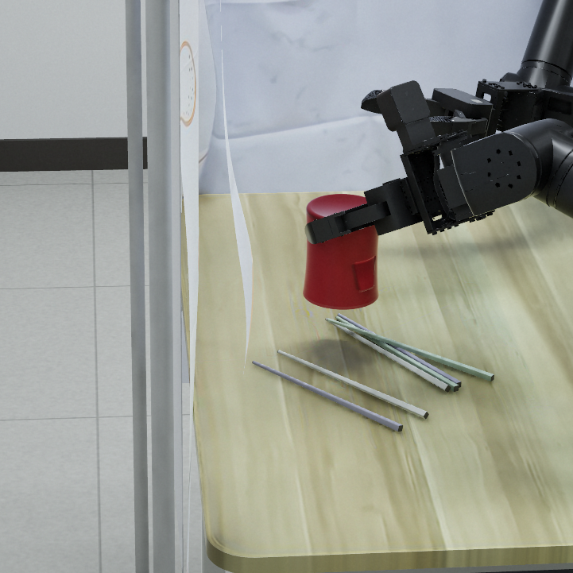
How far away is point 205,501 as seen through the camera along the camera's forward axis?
2297 mm

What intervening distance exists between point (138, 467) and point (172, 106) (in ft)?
4.294

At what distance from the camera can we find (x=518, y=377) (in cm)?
257.7

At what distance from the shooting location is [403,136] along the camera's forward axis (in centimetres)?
241.9

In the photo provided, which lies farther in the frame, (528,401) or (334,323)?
(334,323)

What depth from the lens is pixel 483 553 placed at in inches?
87.34

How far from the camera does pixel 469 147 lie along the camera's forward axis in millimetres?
2298

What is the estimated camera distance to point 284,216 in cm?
303.0

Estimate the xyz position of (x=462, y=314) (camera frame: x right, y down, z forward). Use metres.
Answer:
(0.227, 0.036, 2.740)

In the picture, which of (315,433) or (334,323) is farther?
(334,323)

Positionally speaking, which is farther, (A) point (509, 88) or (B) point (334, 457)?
(A) point (509, 88)

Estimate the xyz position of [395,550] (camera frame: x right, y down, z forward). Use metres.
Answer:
(0.113, 0.274, 2.211)

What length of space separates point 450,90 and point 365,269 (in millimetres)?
386

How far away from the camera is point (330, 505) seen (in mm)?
2292

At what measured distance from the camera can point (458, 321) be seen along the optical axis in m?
2.720

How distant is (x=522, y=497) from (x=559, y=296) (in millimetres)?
537

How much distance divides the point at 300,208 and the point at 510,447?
743 mm
